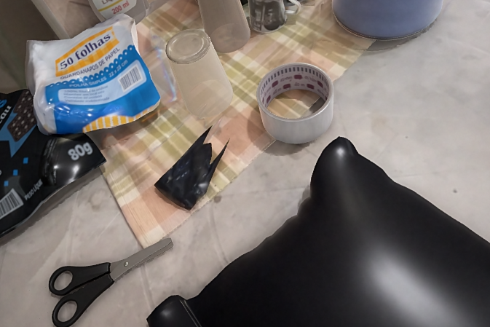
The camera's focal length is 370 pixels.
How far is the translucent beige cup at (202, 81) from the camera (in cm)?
46.9
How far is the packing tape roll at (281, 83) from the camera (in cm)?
44.8
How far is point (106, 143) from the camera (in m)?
0.500
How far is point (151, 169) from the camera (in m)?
0.463
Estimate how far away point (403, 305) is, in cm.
27.2
